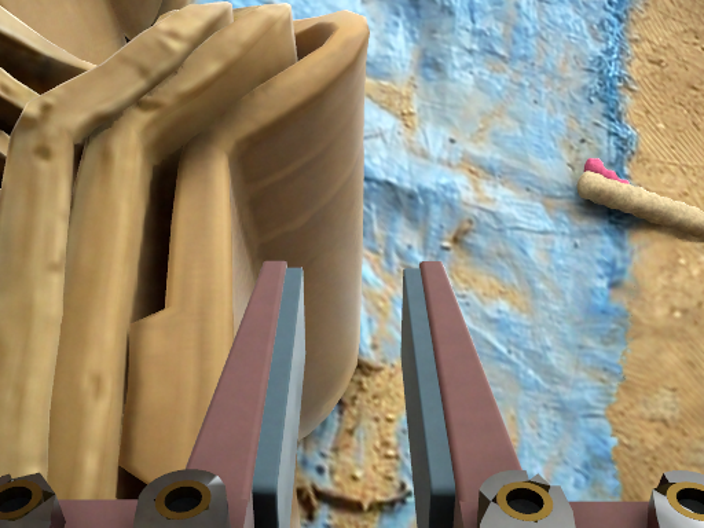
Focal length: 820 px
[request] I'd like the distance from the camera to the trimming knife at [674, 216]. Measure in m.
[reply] ~0.578 m.
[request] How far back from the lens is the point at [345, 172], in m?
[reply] ~0.274 m.
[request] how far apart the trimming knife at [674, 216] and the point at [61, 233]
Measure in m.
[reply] ~0.494 m.
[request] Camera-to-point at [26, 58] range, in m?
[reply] ~0.220 m.
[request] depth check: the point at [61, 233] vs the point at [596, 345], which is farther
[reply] The point at [596, 345].
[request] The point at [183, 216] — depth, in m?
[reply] ~0.197 m.
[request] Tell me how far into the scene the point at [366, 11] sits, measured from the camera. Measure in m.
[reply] ~0.601 m.
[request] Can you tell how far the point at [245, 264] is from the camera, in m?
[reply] ~0.255 m.
